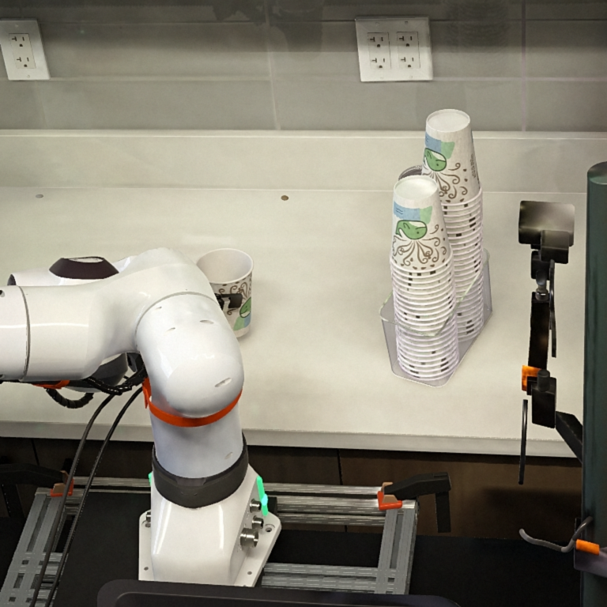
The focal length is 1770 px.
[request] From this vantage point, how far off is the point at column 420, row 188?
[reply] 2.42 m.
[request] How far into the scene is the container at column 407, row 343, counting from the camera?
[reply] 2.52 m.
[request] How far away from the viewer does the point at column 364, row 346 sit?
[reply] 2.65 m.
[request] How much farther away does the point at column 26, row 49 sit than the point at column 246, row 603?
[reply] 0.79 m.
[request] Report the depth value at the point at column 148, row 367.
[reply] 2.05 m.
